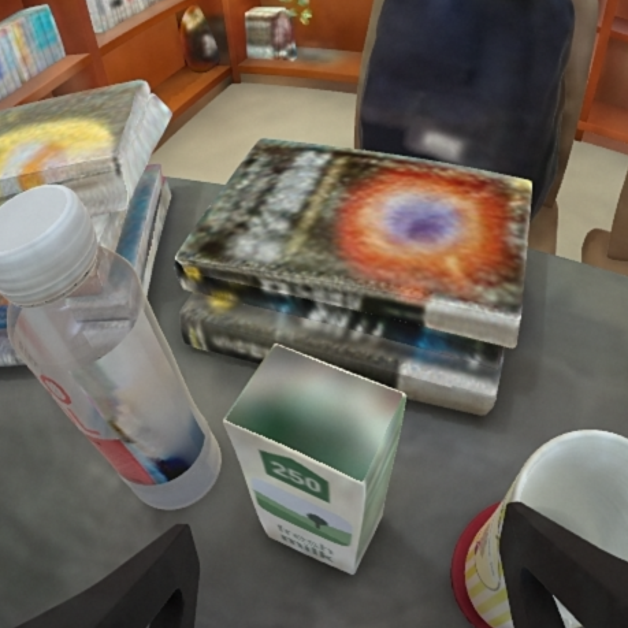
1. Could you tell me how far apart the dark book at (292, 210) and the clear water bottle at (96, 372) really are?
22.1 cm.
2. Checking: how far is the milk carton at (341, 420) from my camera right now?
16.9 cm.
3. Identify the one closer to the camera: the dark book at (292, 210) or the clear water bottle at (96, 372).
The clear water bottle.
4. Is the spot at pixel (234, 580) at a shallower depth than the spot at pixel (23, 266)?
No.
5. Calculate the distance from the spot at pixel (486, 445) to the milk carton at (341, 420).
16.4 cm.
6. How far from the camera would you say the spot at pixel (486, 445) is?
29.6 cm.
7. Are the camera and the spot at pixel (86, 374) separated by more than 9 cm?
Yes.
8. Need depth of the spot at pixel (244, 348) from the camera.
33.7 cm.
